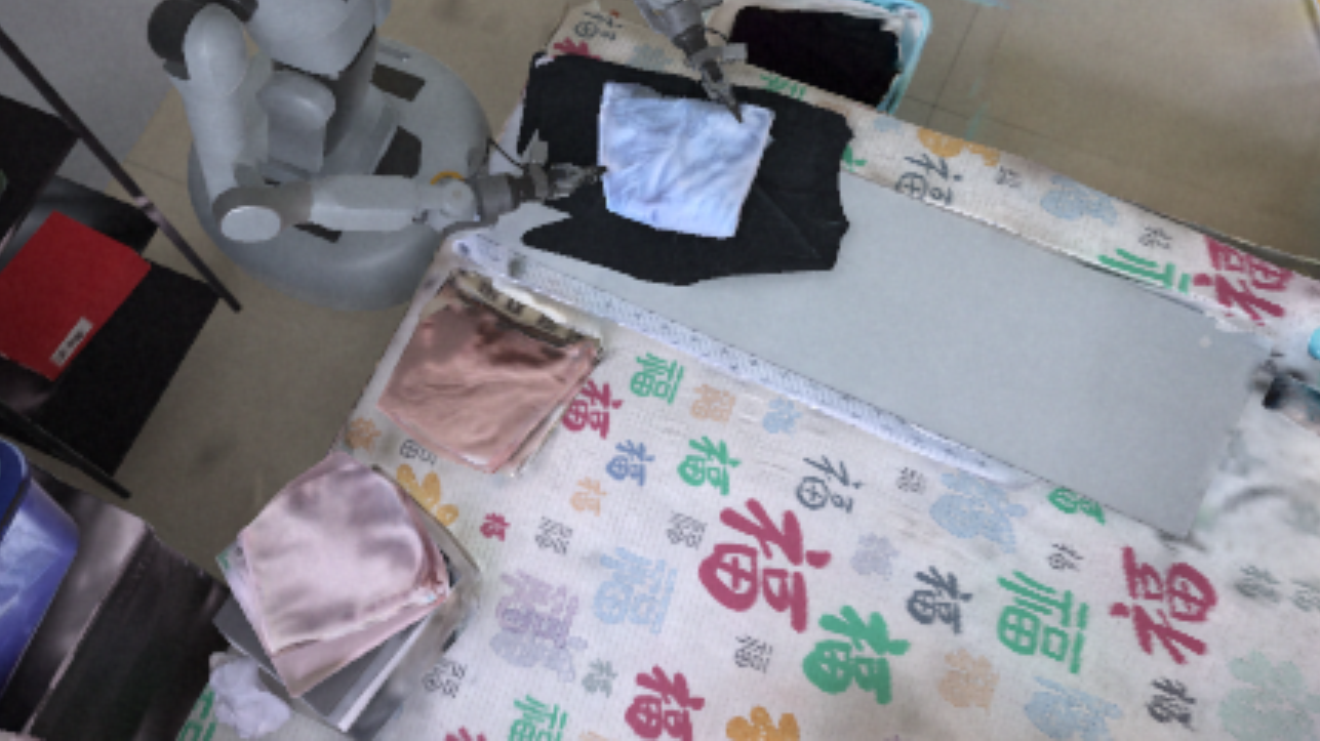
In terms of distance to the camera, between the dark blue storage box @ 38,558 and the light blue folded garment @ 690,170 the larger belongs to the light blue folded garment.
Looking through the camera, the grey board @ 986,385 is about 278 cm away.
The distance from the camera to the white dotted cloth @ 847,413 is 277 cm.
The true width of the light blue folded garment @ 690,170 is 28 cm.
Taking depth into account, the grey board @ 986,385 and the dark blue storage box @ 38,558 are 152 cm apart.
